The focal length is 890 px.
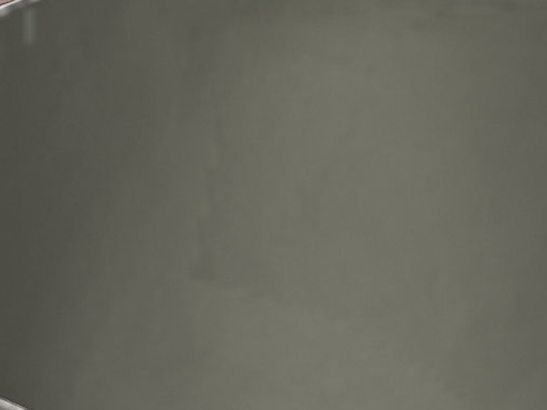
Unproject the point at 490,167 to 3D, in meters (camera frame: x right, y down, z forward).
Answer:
(0.027, -0.005, 0.110)

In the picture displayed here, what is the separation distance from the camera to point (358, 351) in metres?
0.14

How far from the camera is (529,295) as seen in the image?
0.382ft

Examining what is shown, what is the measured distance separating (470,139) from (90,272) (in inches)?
1.96

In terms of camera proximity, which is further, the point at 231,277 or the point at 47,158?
the point at 231,277

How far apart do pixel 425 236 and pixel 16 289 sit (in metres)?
0.05

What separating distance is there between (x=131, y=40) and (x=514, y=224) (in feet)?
0.17

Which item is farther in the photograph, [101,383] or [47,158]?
[101,383]

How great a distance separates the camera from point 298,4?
0.10 meters

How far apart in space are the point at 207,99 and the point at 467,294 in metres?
0.05

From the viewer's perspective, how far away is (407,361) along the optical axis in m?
0.14

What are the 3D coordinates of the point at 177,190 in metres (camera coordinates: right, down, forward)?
(-0.012, -0.002, 0.114)

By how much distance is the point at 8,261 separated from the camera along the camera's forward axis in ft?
0.32

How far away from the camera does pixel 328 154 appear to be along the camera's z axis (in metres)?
0.12

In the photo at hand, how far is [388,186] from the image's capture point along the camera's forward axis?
11.9cm

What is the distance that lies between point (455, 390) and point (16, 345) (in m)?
0.07

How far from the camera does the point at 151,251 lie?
117mm

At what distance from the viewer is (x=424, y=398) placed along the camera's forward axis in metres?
0.14

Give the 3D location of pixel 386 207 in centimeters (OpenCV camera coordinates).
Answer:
(1.6, 0.0, 12.1)

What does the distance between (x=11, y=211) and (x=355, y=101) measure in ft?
0.14
